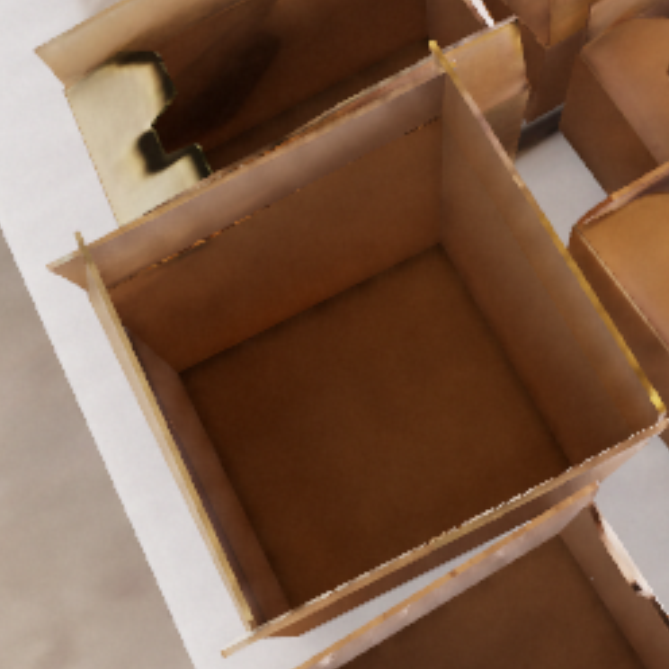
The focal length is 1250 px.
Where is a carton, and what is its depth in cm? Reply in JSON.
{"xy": [346, 397], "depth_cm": 78.6}
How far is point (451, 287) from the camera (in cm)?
79.3
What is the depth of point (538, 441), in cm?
75.5
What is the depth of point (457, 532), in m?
0.468
